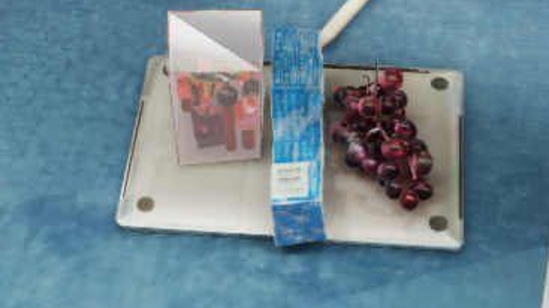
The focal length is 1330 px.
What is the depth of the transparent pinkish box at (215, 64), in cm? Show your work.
True size ≈ 13.7 cm
Edge pixels: (215, 10), (215, 162)
Size in pixels = 162 - 10 = 152 px
Distance from the camera = focal length · true size / size in pixels = 1330 · 13.7 / 152 = 119.9 cm
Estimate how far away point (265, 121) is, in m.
1.222
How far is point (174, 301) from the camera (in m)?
1.112
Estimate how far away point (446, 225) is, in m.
1.126
